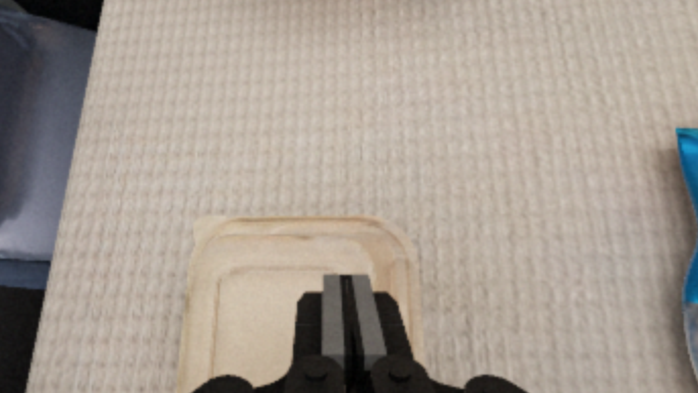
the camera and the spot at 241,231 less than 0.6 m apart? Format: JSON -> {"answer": true}
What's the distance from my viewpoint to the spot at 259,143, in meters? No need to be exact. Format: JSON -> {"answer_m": 0.30}
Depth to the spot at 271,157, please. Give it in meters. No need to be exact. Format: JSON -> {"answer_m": 0.29}
